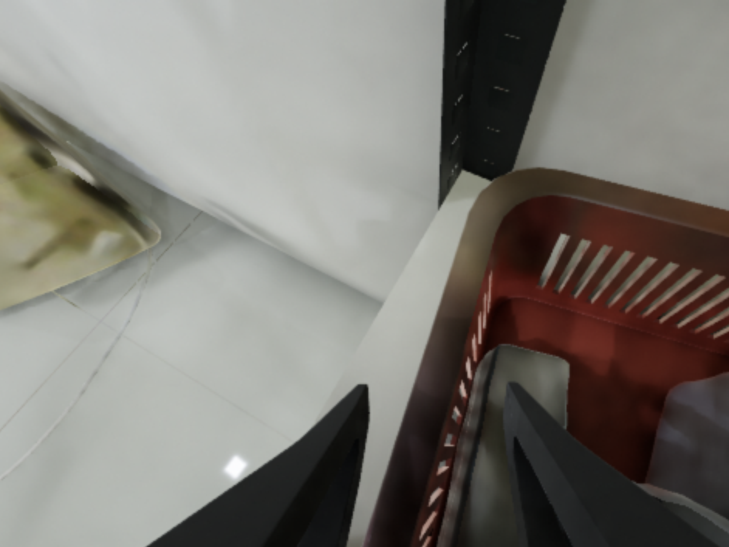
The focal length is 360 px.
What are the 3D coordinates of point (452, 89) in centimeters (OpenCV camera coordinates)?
(4.8, -9.4, 17.4)

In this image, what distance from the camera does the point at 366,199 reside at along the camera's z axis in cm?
42.2

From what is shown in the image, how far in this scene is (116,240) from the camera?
0.916 m

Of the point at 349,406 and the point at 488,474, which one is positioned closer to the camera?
the point at 349,406

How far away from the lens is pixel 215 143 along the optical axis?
1.774 feet

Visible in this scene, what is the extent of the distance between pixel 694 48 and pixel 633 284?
108mm

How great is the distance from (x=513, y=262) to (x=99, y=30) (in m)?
0.504

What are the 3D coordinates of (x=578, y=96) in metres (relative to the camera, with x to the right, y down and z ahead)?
(0.115, -0.094, 0.168)

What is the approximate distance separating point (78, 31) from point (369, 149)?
389mm

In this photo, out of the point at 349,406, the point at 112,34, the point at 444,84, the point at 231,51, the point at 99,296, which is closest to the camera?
the point at 349,406

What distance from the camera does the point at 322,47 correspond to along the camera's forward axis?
256 millimetres

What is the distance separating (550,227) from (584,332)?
85mm

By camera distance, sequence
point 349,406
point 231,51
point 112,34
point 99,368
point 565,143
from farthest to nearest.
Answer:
point 99,368
point 112,34
point 231,51
point 565,143
point 349,406

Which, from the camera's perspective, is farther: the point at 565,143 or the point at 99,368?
the point at 99,368

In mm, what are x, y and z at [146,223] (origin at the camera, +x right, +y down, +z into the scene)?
(-463, -117, 933)

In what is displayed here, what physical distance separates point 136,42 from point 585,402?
0.518m

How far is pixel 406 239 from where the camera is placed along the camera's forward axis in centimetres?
45.5

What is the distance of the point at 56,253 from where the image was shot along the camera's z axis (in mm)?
887

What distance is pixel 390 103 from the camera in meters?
0.261

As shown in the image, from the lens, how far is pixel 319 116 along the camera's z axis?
0.333 meters

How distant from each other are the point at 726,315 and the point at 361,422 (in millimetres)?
194

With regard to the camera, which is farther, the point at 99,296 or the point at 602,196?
the point at 99,296

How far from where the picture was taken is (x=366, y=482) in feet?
0.650
